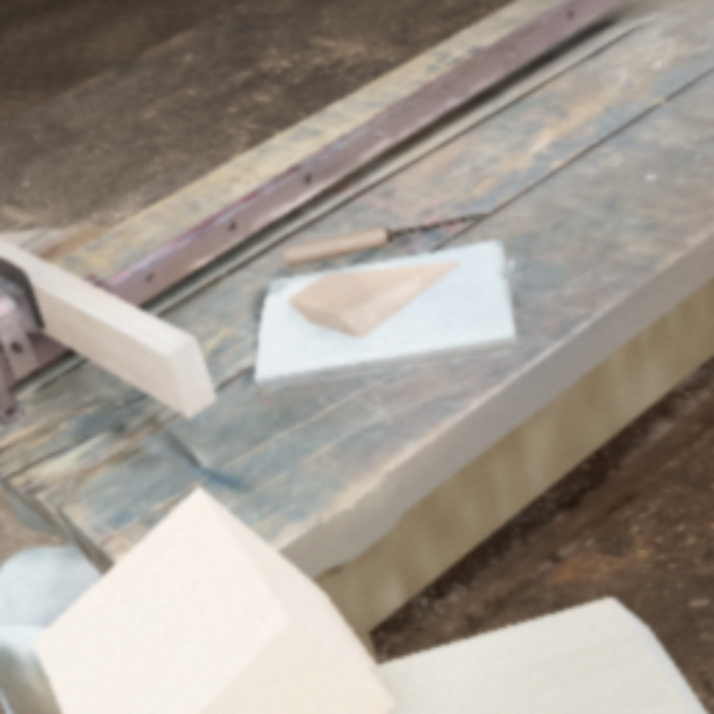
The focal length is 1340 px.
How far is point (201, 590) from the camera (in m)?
0.454
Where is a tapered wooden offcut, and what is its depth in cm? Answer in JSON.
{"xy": [348, 309], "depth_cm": 120.4}
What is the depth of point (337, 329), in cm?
122.8
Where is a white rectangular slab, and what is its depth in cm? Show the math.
Position in the image: (434, 323)
Endpoints: (258, 337), (507, 291)
Span in the image = sqrt((507 - 258)^2 + (337 - 291)^2) = 253 px
Actual span ≈ 23.4 cm
Distance from the camera = focal length * actual span / span in the image = 1340 * 23.4 / 253 = 123.9 cm
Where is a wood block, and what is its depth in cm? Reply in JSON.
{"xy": [206, 684], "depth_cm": 42.9}
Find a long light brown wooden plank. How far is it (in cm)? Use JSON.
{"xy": [126, 337], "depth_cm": 109.0}
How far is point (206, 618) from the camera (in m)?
0.446
